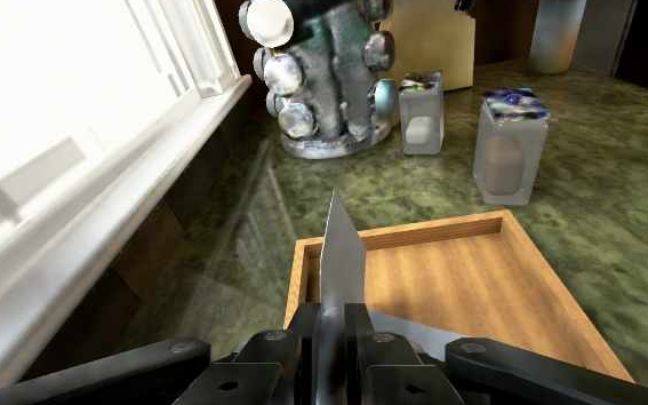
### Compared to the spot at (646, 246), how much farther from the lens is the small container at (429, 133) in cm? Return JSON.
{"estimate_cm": 15.1}

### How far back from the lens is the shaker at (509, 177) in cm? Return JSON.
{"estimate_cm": 27.2}

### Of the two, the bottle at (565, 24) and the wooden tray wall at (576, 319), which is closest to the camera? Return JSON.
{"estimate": "wooden tray wall"}

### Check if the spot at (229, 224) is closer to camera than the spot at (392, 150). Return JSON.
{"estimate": true}

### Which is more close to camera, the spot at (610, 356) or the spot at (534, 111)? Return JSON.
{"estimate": "spot at (610, 356)"}

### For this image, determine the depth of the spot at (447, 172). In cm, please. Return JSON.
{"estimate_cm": 35.8}

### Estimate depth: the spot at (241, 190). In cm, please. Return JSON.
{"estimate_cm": 42.5}

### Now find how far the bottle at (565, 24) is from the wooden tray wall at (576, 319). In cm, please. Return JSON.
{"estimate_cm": 51.7}

